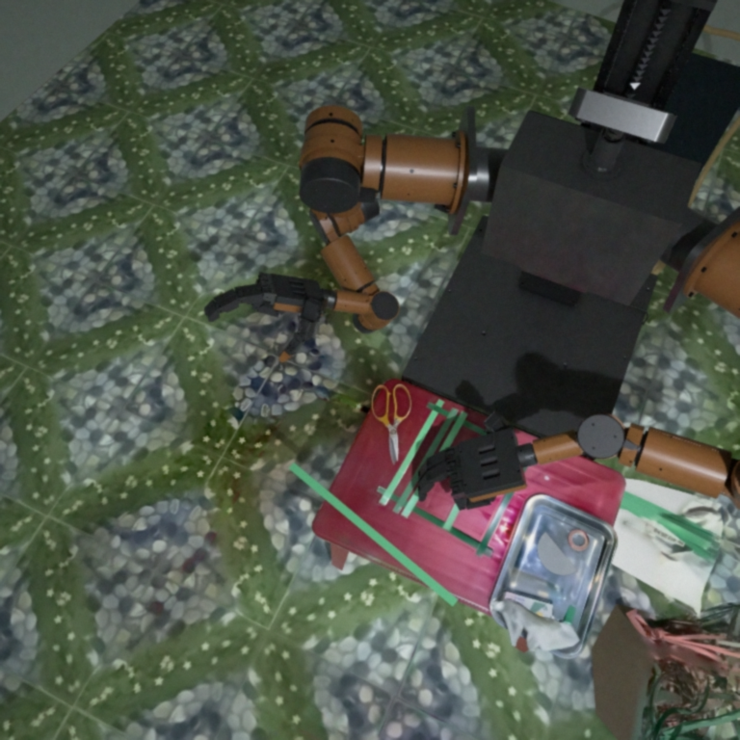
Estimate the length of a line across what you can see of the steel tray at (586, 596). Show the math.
True size ≈ 20.9 cm
Opposite edges: (505, 559), (602, 594)
Size in pixels = √((602 − 505)² + (594 − 559)²) = 103 px
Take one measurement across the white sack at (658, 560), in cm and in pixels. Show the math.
True size ≈ 15.5 cm
Opposite edges: (646, 583), (672, 537)
Size in pixels = √((672 − 646)² + (583 − 537)²) = 53 px
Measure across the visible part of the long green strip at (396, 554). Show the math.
True size ≈ 47.8 cm
Opposite edges: (291, 465), (455, 603)
Size in pixels = √((455 − 291)² + (603 − 465)²) = 214 px
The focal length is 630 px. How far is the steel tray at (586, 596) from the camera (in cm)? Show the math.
Distance = focal length × true size ÷ size in pixels = 630 × 20.9 ÷ 103 = 127.8 cm
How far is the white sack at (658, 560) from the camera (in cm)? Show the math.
Distance = focal length × true size ÷ size in pixels = 630 × 15.5 ÷ 53 = 184.2 cm
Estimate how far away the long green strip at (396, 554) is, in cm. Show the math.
Distance = focal length × true size ÷ size in pixels = 630 × 47.8 ÷ 214 = 140.7 cm
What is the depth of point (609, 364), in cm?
167.7
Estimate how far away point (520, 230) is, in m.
1.288
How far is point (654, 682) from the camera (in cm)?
161.3
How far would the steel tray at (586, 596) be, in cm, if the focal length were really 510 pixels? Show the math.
Distance = focal length × true size ÷ size in pixels = 510 × 20.9 ÷ 103 = 103.5 cm
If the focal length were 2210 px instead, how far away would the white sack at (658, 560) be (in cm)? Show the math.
Distance = focal length × true size ÷ size in pixels = 2210 × 15.5 ÷ 53 = 646.3 cm
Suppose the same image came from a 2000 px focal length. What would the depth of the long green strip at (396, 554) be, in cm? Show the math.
Distance = focal length × true size ÷ size in pixels = 2000 × 47.8 ÷ 214 = 446.7 cm
